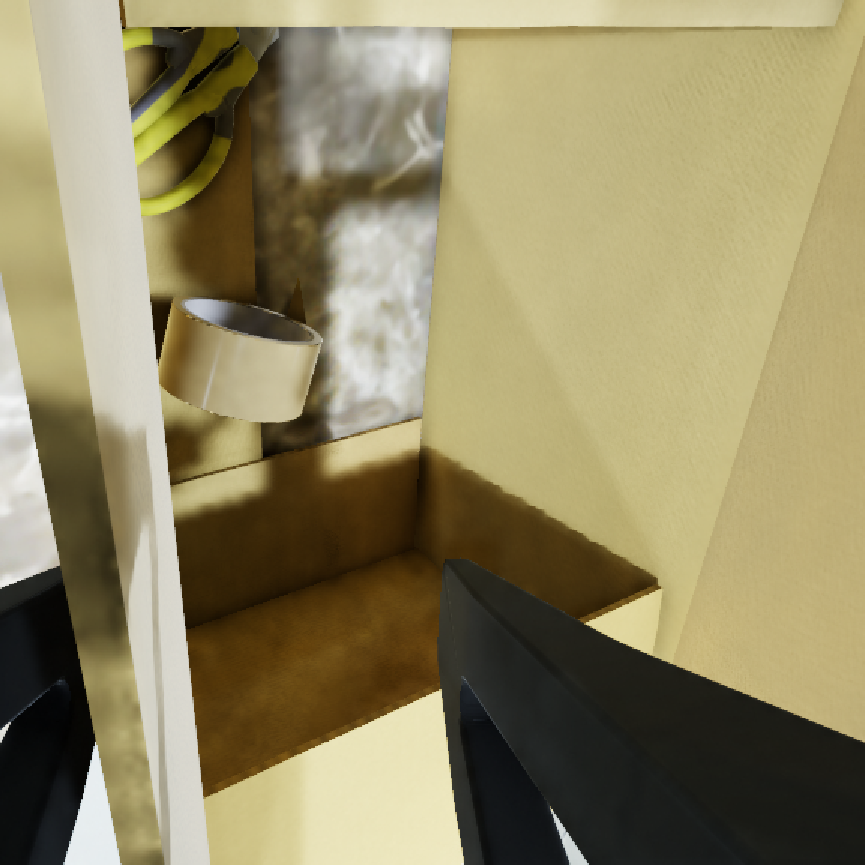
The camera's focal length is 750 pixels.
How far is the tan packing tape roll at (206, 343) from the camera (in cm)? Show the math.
True size: about 8.7 cm
Edges: (166, 327), (316, 359)
Apparent size = sqrt((316 - 166)^2 + (359 - 327)^2) = 153 px
Distance = focal length * true size / apparent size = 750 * 8.7 / 153 = 42.6 cm
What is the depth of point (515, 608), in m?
0.063
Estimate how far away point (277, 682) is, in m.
0.530
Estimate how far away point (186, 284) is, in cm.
46.4
